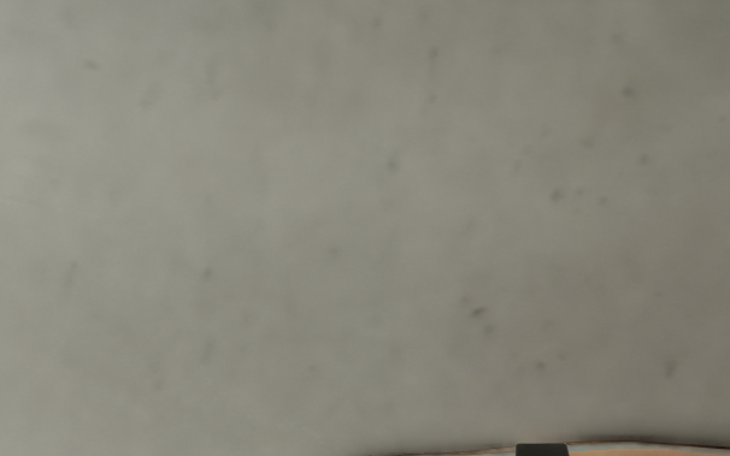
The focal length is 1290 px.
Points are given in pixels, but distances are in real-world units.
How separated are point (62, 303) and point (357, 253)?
75mm

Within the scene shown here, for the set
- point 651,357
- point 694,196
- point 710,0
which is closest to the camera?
point 710,0

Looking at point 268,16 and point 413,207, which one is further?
point 413,207

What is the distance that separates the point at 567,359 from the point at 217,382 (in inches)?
3.47

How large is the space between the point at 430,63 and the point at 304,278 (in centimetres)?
6.3

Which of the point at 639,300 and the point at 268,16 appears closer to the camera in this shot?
the point at 268,16

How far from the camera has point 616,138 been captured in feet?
0.948

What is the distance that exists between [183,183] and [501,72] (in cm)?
7.8

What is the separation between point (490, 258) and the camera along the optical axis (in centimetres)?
30.5

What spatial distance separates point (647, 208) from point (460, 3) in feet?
0.216

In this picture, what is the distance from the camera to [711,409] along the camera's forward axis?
12.71 inches

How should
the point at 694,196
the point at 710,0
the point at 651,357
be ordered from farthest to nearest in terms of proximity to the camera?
the point at 651,357, the point at 694,196, the point at 710,0

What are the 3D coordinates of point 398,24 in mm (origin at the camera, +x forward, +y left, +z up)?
(279, -7, 44)

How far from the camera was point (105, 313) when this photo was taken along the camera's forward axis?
319 mm

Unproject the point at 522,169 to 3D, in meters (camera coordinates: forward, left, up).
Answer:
(0.294, -0.036, 0.013)

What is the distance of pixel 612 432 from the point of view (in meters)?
0.328

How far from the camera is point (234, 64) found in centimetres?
28.5

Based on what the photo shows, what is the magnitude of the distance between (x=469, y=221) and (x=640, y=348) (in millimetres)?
55

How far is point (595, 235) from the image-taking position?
0.987 feet

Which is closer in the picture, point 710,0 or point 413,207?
point 710,0

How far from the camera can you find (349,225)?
30.3 cm

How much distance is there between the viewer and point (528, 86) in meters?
0.284

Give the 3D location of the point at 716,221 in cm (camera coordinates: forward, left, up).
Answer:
(29.8, -8.1, 0.1)
